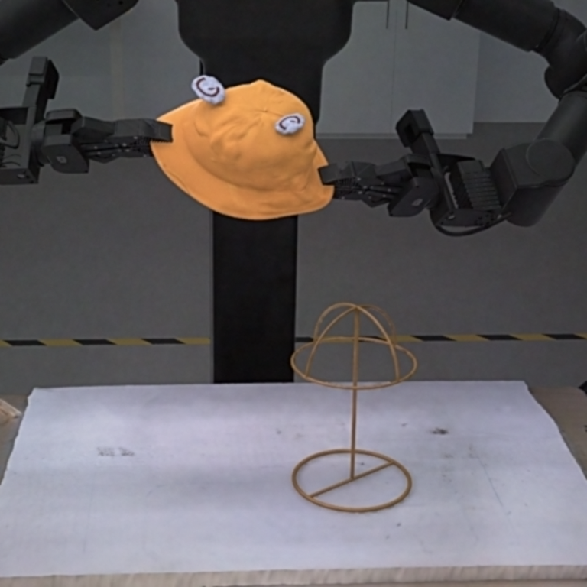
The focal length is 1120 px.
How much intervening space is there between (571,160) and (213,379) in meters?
0.803

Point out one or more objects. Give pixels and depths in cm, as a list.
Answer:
- yellow bucket hat (215, 162): 139.5 cm
- brown wire hat stand (354, 406): 147.6 cm

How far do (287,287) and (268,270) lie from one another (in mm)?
47

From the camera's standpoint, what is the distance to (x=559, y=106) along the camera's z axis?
167.9 centimetres

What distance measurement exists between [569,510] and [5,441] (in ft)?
2.640

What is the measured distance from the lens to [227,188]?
1.418 meters

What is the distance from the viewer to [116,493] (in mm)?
1476

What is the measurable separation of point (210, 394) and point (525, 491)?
0.518 meters

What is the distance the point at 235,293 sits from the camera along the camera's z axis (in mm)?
1982

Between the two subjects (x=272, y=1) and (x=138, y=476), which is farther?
(x=272, y=1)

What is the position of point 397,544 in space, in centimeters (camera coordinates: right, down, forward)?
(12.7, 30.8, 137.9)

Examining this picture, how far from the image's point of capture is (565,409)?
177.8 cm

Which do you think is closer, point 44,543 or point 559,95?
point 44,543

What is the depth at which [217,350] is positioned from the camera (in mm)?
2021

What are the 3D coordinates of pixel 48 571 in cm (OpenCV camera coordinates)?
(-28.6, 32.5, 131.5)

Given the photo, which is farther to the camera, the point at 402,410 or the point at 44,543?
the point at 402,410

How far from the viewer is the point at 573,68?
5.571 ft

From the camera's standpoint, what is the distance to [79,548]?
1358 millimetres
